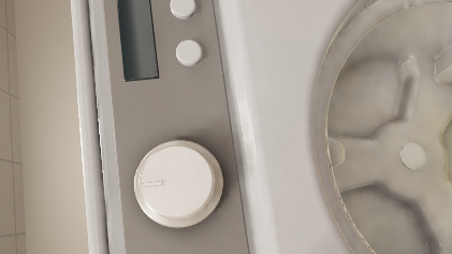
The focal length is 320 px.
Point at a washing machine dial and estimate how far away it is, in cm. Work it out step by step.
Position in the image: (166, 197)
Opposite edges: (134, 183), (223, 183)
Apparent size = 223 − 134 = 89 px
True size ≈ 5.0 cm
Depth = focal length × true size ÷ apparent size = 320 × 5.0 ÷ 89 = 18.0 cm
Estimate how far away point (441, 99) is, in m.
0.320
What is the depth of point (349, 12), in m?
0.208
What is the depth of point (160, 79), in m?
0.196
